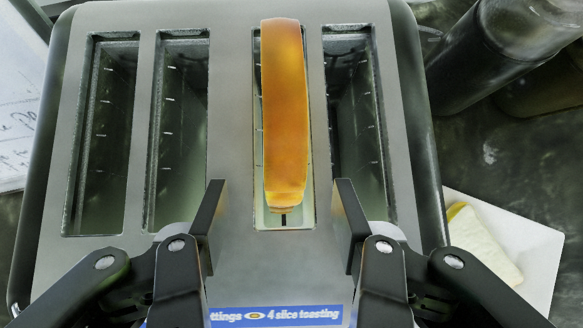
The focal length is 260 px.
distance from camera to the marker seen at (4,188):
32 centimetres
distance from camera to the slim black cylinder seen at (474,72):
28 centimetres
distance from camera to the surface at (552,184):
36 centimetres
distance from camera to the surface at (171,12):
18 centimetres
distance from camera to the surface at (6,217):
32 centimetres
